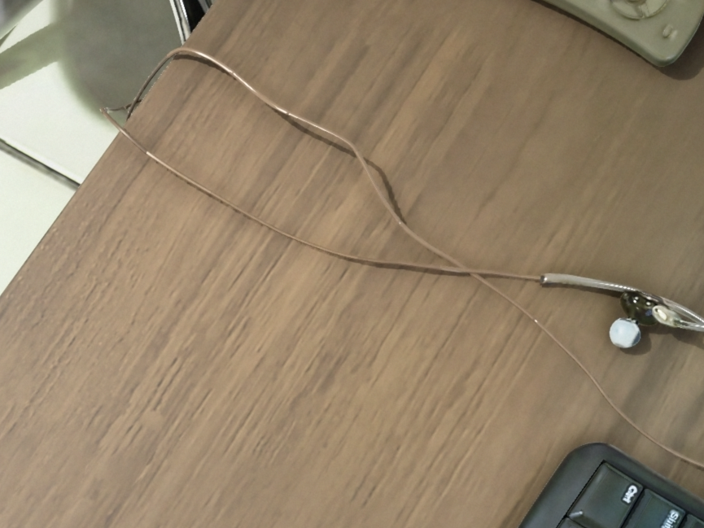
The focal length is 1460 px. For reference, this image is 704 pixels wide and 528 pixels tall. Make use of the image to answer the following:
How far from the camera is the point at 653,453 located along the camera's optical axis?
616mm

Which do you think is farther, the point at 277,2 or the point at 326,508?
the point at 277,2

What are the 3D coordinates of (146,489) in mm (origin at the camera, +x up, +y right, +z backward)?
(-94, -85, -607)

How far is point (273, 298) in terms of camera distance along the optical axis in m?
0.638

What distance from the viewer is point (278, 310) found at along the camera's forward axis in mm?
636

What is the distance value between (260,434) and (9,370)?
0.111m

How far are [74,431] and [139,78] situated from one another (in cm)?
92.8

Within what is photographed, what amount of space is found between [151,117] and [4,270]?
2.618ft

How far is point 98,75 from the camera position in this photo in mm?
1500

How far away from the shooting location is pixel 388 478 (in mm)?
610

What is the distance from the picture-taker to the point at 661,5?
26.40 inches

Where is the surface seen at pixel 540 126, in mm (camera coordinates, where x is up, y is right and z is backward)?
(63, 86, -669)

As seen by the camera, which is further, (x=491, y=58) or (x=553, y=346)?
(x=491, y=58)

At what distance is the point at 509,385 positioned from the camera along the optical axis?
625 millimetres

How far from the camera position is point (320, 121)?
66.8 centimetres

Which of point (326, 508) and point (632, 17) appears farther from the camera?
point (632, 17)

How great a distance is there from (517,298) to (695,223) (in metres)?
0.089
